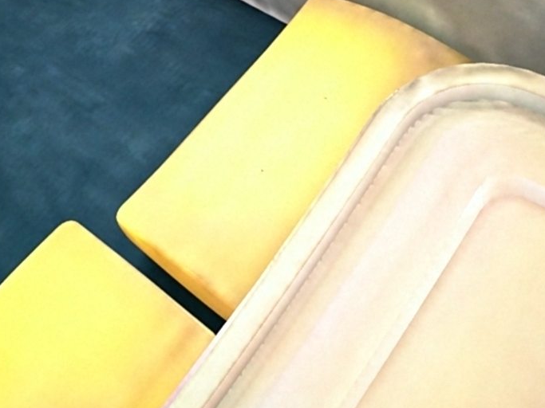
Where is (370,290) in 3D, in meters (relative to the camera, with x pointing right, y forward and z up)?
(0.021, 0.125, -0.019)

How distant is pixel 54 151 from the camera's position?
0.227 m

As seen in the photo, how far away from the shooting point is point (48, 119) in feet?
0.771

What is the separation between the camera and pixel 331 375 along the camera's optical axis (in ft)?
0.386

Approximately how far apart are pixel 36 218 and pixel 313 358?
14.0cm

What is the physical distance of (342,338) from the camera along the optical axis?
0.121m

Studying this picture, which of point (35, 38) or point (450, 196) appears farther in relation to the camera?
point (35, 38)

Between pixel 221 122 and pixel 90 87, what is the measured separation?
0.295 feet

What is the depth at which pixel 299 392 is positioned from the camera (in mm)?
117

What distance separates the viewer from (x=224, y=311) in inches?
6.38

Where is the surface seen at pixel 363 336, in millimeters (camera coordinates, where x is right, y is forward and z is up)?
(19, 120, -28)

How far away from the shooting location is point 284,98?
0.597 ft

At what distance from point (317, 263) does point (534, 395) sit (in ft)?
0.168

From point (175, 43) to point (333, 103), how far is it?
10.1 centimetres

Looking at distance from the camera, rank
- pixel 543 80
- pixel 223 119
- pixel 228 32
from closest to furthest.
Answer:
pixel 543 80 < pixel 223 119 < pixel 228 32

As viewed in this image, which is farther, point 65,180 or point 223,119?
point 65,180

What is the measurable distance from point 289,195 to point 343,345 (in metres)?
0.057

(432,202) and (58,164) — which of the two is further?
(58,164)

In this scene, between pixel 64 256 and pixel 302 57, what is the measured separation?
10.0 centimetres

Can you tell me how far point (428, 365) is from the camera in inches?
4.71

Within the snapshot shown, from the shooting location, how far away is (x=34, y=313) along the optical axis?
14.9cm

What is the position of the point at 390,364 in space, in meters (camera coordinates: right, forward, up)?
(0.025, 0.120, -0.034)

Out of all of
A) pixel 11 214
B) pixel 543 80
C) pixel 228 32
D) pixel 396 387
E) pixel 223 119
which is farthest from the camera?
pixel 228 32
